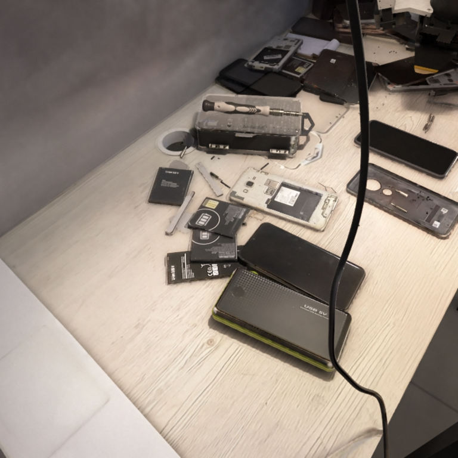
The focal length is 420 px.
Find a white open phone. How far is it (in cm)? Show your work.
Location: (258, 195)
Endpoints: (237, 182), (332, 214)
Span in pixels = √((332 - 237)² + (214 - 182)²) = 100 px
Actual span ≈ 14.8 cm
Depth = focal length × actual span / span in pixels = 420 × 14.8 / 100 = 62.2 cm
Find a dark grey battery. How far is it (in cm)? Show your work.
Location: (217, 217)
Endpoints: (197, 210), (242, 223)
Span in pixels = √((242 - 197)² + (223 - 210)²) = 47 px
Actual span ≈ 6.9 cm
Depth = focal length × actual span / span in pixels = 420 × 6.9 / 47 = 61.7 cm
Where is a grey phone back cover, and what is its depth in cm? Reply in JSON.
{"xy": [446, 218], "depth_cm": 58.2}
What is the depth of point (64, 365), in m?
0.453
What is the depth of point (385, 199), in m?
0.607
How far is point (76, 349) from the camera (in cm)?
46.4
